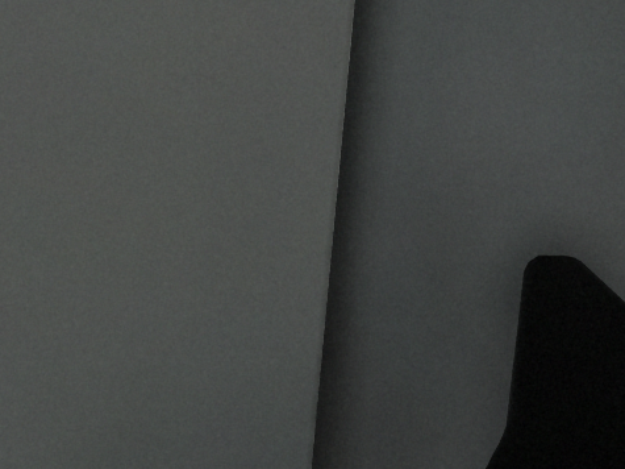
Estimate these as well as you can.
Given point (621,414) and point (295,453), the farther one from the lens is point (295,453).
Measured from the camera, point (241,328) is 10.0 cm away.
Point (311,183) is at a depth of 10.1 cm.
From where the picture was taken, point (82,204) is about 9.6 cm away.
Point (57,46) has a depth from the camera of 9.6 cm.
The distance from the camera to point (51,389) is 9.6 cm.
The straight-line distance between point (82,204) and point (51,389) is 1.5 cm.
